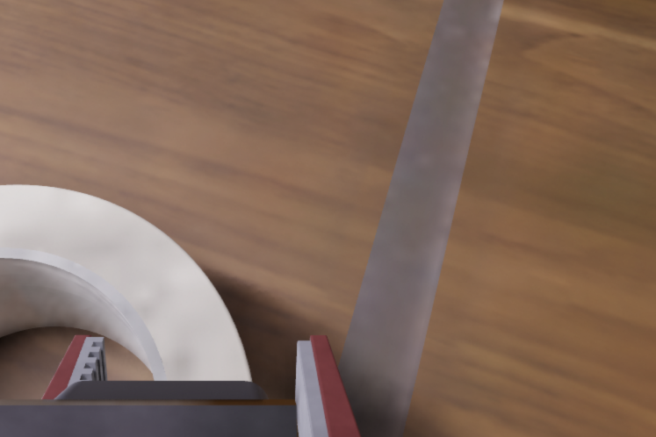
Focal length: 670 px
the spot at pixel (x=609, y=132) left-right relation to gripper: right
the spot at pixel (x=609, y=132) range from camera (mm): 228
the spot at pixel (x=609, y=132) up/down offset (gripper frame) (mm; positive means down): -33
